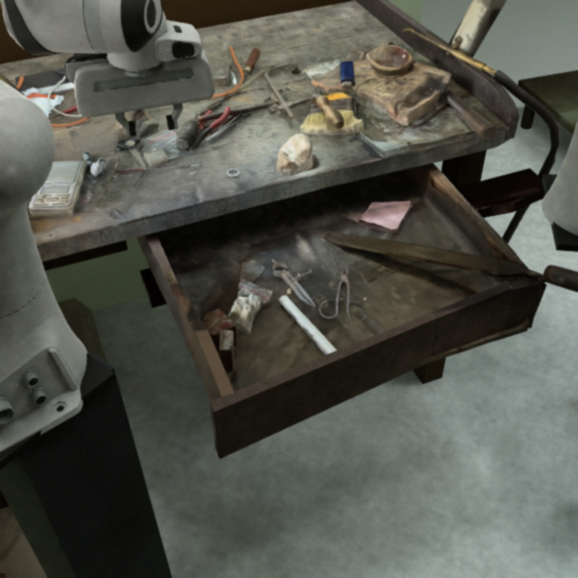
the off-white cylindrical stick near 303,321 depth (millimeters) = 1053
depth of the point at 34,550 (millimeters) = 1117
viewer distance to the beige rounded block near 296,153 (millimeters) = 1141
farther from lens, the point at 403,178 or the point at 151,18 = point at 403,178
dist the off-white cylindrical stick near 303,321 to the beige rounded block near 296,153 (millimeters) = 274
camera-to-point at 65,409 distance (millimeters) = 803
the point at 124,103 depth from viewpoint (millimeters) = 1051
